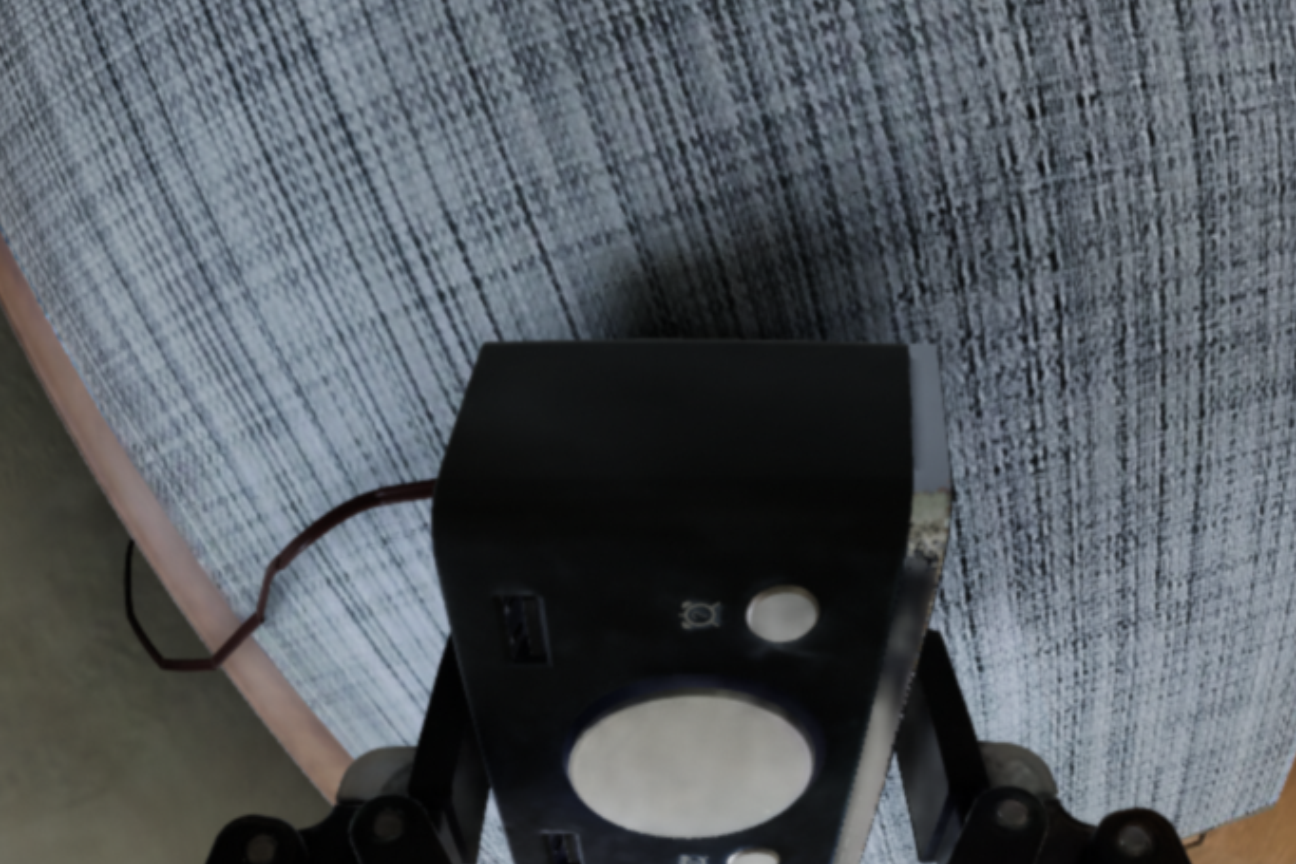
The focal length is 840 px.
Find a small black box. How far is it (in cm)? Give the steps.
Location: (692, 686)
Edge pixels: (447, 614), (931, 614)
Apparent size = 931 - 447 = 484 px
Real size: about 6.8 cm
Distance from the camera = focal length * real size / apparent size = 840 * 6.8 / 484 = 11.8 cm
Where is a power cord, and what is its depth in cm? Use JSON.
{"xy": [382, 500], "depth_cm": 17.3}
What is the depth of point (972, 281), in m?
0.165
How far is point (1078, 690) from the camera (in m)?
0.236
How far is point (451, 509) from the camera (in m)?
0.107
